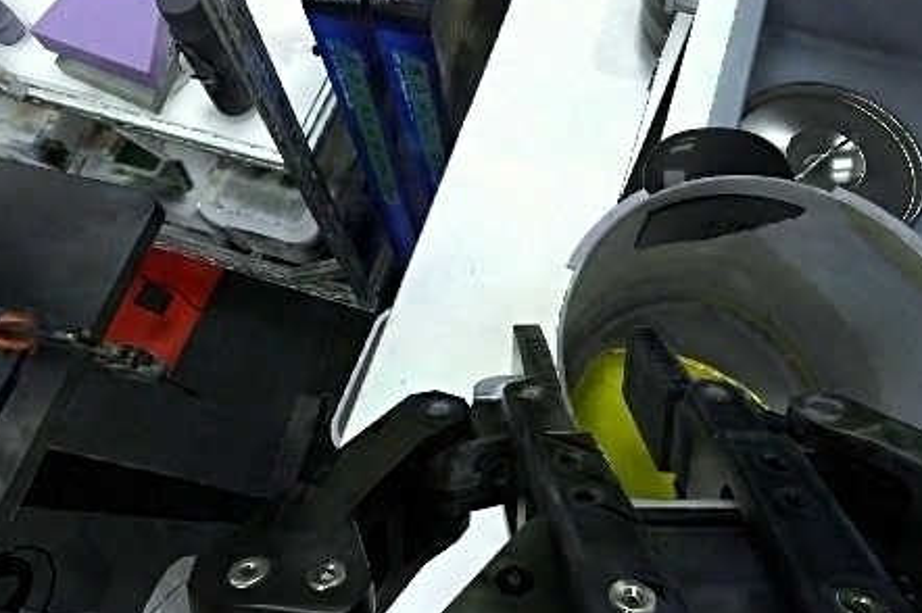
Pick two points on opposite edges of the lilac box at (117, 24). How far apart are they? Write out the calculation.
True span: about 22.3 cm
Endpoints: (54, 1), (170, 43)
Span in the image = sqrt((170 - 54)^2 + (43 - 1)^2) = 123 px
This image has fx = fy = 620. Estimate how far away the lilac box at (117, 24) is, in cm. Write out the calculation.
Distance = focal length * true span / span in the image = 620 * 22.3 / 123 = 112.4 cm
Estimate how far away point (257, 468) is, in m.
1.609
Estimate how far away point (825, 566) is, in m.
0.073
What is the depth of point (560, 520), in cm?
8.0
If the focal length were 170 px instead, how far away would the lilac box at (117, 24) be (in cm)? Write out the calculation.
Distance = focal length * true span / span in the image = 170 * 22.3 / 123 = 30.8 cm
